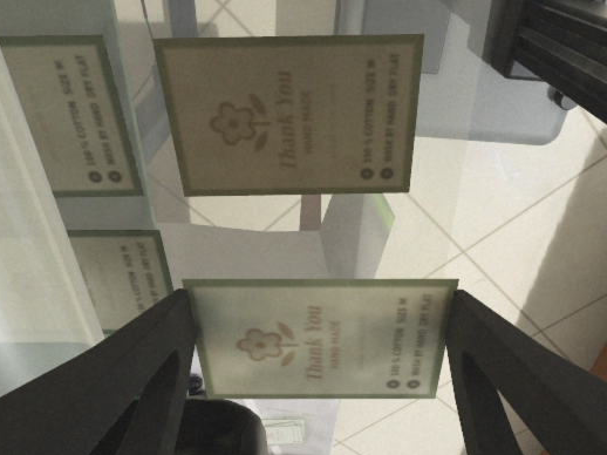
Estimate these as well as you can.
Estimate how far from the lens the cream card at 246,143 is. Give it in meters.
0.122 meters
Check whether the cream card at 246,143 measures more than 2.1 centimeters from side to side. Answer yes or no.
Yes
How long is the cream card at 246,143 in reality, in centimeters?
6.3 centimeters
